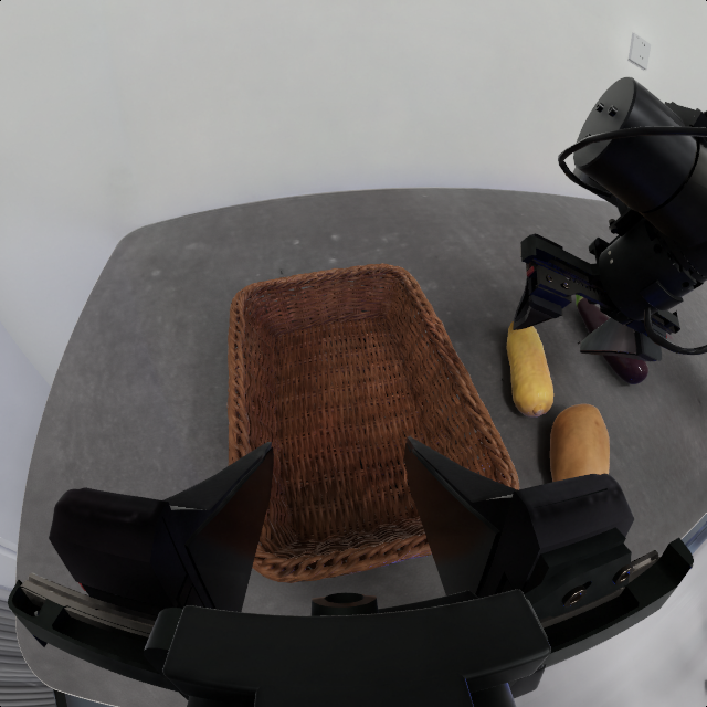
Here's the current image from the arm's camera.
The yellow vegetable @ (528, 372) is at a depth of 30.4 cm.
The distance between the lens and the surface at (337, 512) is 25.1 cm.
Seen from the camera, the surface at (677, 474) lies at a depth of 25.5 cm.
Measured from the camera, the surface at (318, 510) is 25.0 cm away.
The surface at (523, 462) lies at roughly 28.5 cm from the camera.
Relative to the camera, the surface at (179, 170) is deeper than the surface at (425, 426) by 25.6 cm.
